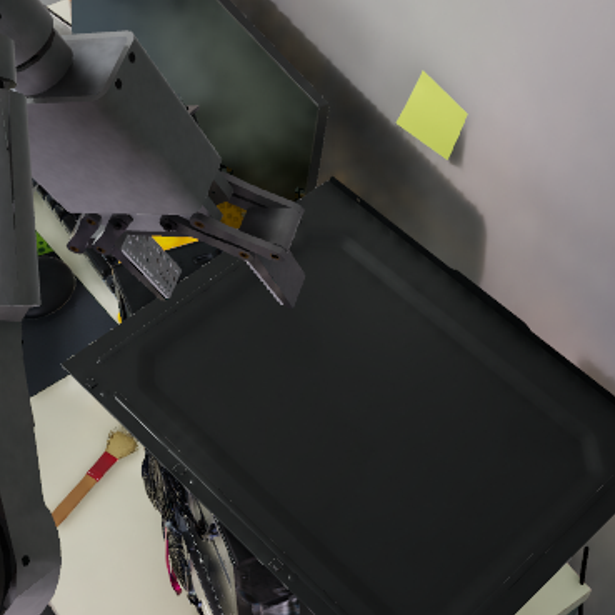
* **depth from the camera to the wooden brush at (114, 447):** 1.462 metres.
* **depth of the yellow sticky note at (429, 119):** 1.339 metres.
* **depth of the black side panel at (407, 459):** 0.986 metres.
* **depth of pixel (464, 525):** 0.951 metres.
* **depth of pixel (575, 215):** 1.209 metres.
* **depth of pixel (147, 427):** 0.995 metres.
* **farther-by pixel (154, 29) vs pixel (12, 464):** 0.996 metres.
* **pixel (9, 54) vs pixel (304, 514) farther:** Pixel (304, 514).
